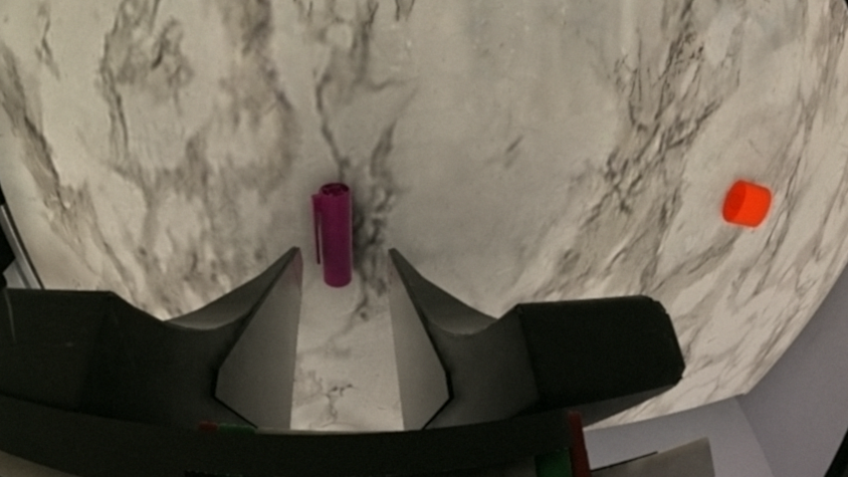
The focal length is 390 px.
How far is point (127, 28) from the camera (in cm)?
11.0
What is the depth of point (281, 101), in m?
0.132
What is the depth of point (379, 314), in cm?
19.7
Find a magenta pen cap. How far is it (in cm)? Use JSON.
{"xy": [336, 236], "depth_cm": 15.2}
